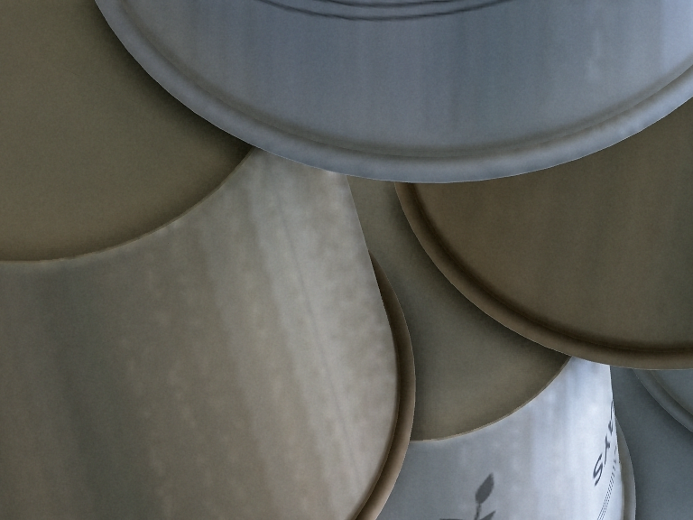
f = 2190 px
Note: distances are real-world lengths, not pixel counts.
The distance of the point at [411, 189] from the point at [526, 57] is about 10.5 cm.
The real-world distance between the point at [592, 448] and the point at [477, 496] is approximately 2.6 cm.
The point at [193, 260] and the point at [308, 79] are 2.3 cm apart.
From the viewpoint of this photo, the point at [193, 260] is 21.3 cm away.
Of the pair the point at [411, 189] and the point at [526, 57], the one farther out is the point at [411, 189].
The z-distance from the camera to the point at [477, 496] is 30.1 cm.
